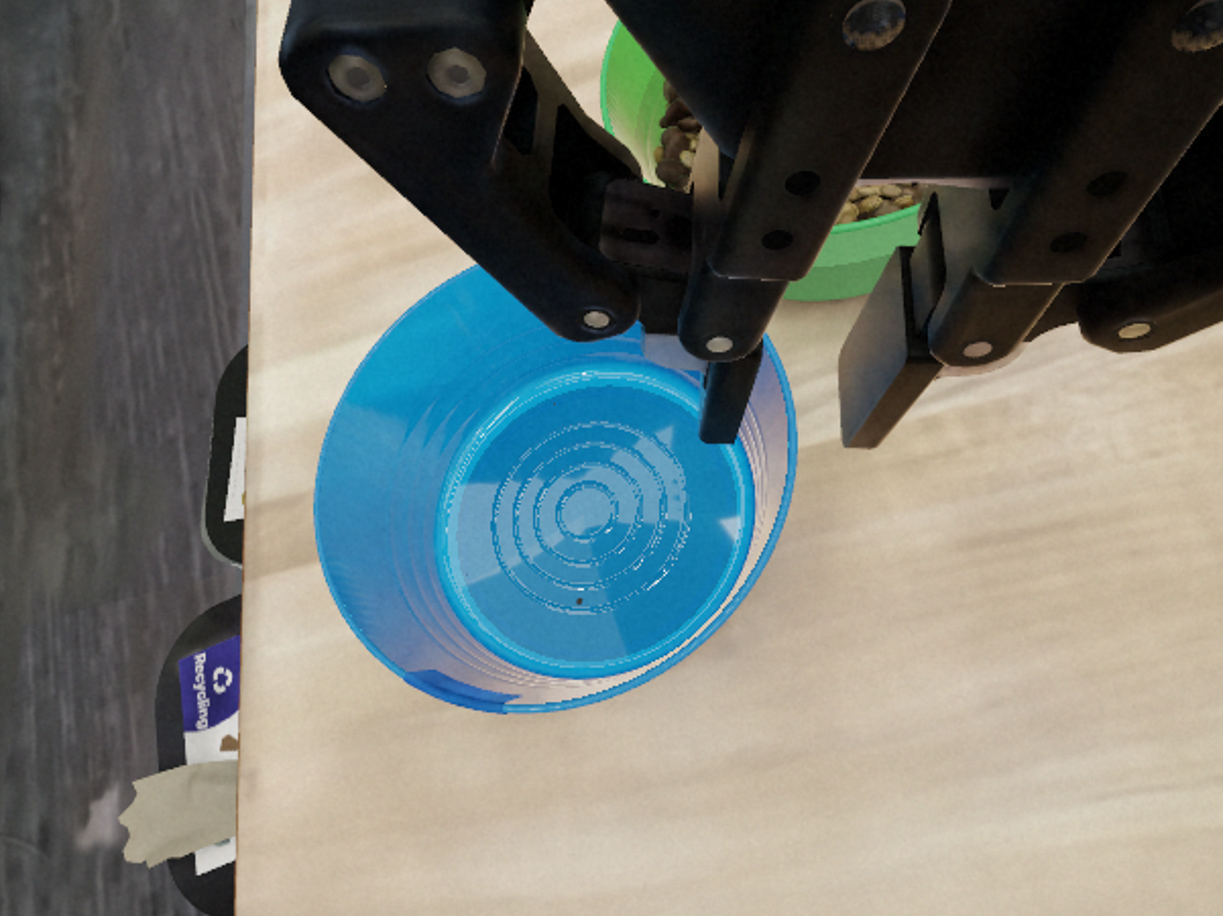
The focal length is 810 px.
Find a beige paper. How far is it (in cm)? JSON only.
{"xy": [206, 792], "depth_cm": 75.3}
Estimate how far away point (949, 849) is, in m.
0.181
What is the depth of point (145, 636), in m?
1.503
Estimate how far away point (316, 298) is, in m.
0.298
